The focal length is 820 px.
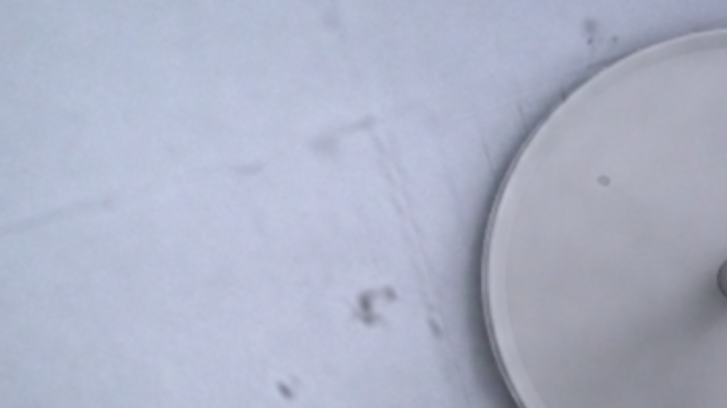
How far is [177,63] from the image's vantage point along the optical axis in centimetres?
36.1

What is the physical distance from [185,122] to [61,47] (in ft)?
0.207

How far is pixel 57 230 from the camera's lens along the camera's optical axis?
0.353 m

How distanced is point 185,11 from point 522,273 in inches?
7.28

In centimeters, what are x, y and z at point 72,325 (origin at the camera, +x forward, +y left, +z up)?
(35.1, 12.8, -5.3)

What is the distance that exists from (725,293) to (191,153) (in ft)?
0.763

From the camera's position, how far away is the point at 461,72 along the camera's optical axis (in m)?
0.372

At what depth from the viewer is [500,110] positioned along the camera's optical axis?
373mm

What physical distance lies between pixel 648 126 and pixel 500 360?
0.116 m

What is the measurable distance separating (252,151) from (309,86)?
0.038m

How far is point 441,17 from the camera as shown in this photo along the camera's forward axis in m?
0.373

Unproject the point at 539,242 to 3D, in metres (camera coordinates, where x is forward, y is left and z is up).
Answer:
(0.357, -0.074, -0.017)

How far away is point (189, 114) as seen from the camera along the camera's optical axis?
360mm

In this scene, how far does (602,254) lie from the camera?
1.167 ft

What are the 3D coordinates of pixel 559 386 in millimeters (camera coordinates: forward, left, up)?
(352, -83, -78)

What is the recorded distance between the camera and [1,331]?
1.142 feet

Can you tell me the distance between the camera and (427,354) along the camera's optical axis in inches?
14.36

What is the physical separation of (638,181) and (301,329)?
0.157 m
